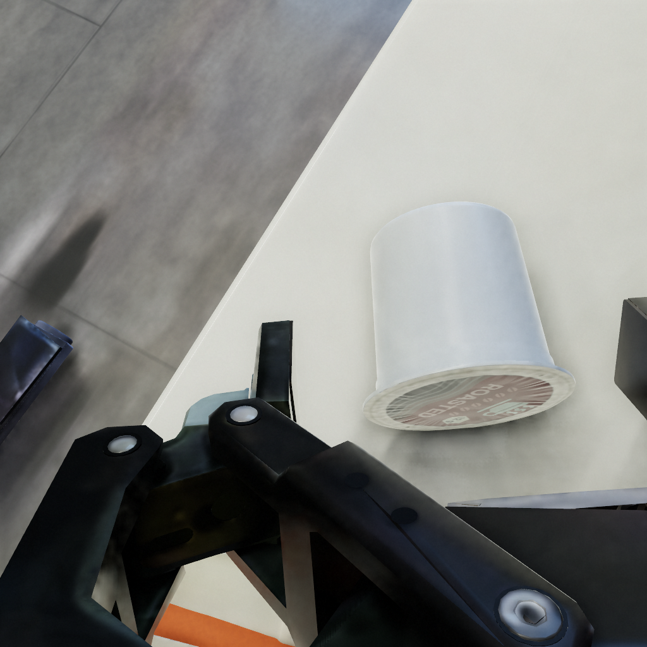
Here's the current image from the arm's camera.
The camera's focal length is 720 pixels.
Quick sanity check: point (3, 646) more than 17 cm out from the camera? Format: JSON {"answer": false}
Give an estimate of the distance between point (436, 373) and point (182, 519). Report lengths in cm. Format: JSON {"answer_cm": 6.7}
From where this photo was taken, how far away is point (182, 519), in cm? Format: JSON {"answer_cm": 11.0}
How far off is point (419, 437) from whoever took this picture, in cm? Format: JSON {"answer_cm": 19.7}
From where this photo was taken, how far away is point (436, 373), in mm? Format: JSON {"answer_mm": 155}
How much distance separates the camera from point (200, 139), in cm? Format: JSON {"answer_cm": 120.1}
